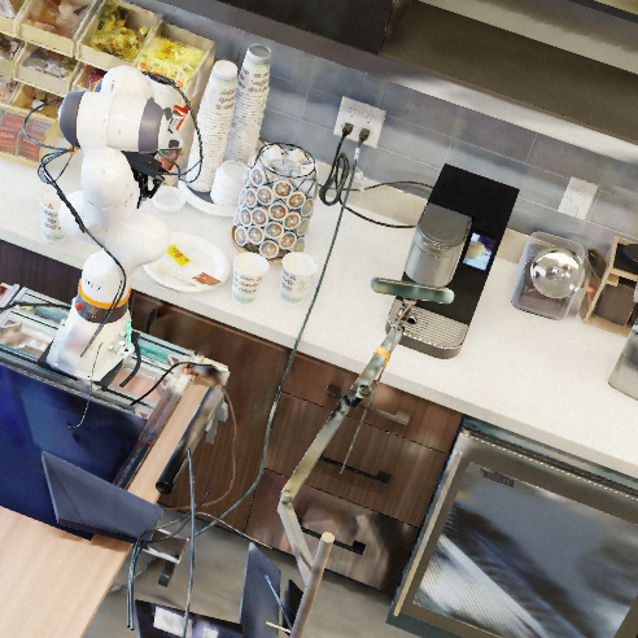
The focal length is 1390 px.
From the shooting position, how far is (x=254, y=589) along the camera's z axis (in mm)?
2831

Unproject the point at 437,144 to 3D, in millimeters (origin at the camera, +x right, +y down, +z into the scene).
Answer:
(312, -458, 3663)

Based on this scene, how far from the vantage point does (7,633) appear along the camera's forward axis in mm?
2695

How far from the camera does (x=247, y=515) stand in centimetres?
384.9

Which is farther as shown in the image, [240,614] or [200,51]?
[200,51]

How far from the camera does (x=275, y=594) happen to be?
279.3cm

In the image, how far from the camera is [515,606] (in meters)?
3.642

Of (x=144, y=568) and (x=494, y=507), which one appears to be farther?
(x=144, y=568)

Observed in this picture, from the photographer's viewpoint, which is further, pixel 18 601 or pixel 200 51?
pixel 200 51

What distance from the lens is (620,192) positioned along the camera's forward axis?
358.5 cm

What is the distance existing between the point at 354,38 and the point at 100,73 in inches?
34.04

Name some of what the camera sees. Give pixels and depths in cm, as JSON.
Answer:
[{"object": "flat black box", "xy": [162, 636], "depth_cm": 266.1}, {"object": "clear container", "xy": [519, 301], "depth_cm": 363.5}, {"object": "kitchen appliance", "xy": [542, 575], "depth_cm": 354.6}]

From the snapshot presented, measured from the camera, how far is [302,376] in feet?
11.430

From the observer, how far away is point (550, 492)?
11.068ft

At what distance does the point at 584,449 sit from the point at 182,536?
1244 millimetres

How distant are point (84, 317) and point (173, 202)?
63.1 centimetres

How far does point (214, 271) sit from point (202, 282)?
0.248 feet

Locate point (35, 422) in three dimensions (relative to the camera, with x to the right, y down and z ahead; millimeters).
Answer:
(-619, 225, 3034)
